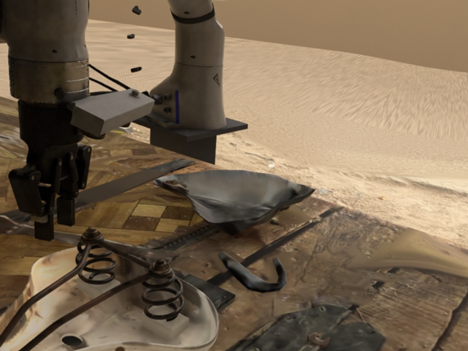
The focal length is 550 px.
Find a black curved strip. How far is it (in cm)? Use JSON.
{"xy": [250, 285], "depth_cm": 64.4}
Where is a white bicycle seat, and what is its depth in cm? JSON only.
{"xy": [111, 291], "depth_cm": 50.1}
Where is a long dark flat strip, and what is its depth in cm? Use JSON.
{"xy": [140, 177], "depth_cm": 95.2}
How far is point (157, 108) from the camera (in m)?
1.293
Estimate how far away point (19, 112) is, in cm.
64.0
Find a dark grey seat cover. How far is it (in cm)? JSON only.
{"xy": [232, 192], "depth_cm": 88.7}
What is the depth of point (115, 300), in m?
0.581
